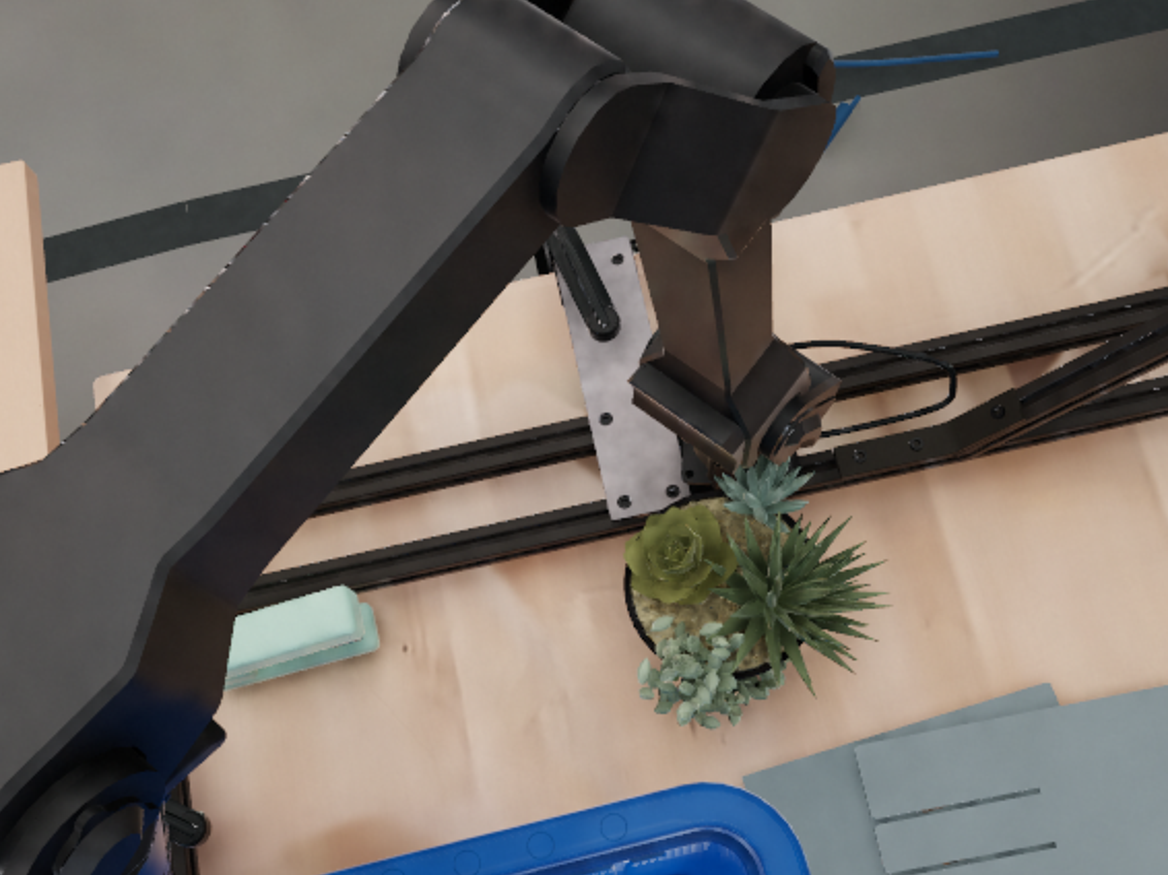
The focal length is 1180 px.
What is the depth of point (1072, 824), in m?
0.655
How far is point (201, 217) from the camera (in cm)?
172.7
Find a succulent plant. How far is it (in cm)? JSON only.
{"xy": [723, 547], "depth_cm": 63.6}
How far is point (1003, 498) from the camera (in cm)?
71.2
